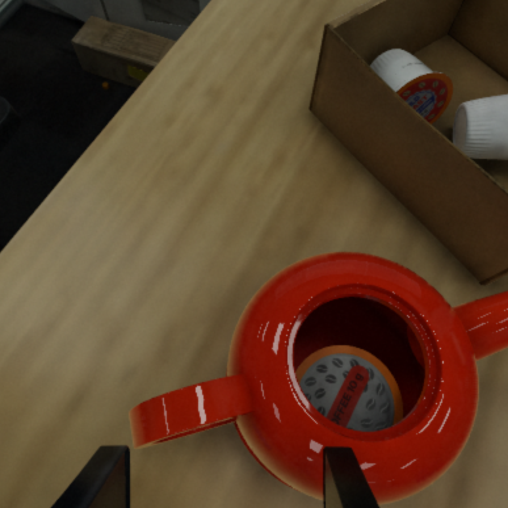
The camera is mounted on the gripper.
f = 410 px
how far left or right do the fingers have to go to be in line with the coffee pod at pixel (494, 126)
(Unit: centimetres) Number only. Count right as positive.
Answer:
+15.6
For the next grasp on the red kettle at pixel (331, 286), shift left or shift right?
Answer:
right
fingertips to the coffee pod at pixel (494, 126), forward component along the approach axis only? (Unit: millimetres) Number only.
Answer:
147
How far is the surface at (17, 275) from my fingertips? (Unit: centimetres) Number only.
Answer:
20.9
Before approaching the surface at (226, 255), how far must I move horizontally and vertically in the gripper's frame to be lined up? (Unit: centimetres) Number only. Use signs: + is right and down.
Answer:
(-1.1, -5.8)
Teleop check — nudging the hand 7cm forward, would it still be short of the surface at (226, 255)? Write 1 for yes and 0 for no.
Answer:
1
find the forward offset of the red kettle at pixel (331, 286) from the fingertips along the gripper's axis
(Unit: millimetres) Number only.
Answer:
56
